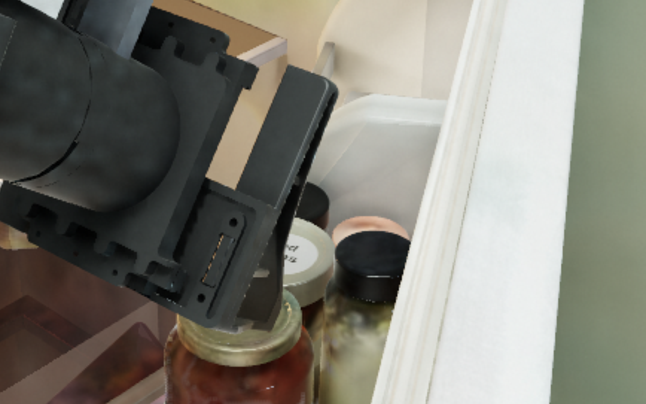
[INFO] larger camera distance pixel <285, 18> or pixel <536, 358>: Pixel <285, 18>
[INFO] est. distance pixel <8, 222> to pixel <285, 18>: 0.646 m
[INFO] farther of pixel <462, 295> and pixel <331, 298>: Pixel <331, 298>
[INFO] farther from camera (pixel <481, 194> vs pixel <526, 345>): Pixel <481, 194>
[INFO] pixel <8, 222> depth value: 0.533 m
